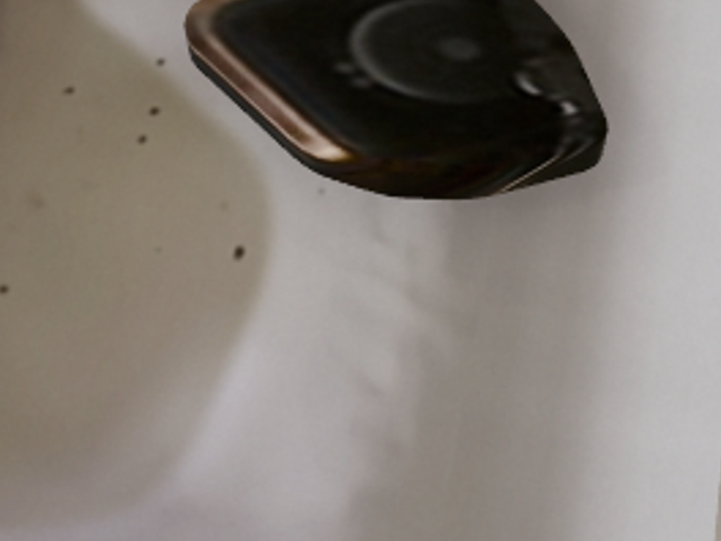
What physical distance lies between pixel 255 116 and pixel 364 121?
1.9 cm

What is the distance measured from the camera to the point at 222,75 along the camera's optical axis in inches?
9.56

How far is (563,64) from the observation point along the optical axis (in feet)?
0.788

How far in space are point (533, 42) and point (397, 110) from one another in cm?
2.4

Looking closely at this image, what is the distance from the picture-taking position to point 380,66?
240 millimetres

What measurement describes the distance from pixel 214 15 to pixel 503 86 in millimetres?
47

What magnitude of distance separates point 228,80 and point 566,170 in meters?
0.054

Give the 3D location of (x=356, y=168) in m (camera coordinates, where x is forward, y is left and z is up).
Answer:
(0.235, 0.001, 0.015)

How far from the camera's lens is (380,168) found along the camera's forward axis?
0.764 ft

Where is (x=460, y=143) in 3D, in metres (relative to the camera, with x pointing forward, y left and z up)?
(0.234, -0.015, 0.019)

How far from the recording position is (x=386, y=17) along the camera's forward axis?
245 millimetres

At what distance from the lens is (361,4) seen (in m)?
0.246

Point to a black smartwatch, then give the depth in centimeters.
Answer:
(427, 96), 23.8 centimeters

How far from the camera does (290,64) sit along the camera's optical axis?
0.241m

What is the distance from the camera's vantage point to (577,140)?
9.21 inches
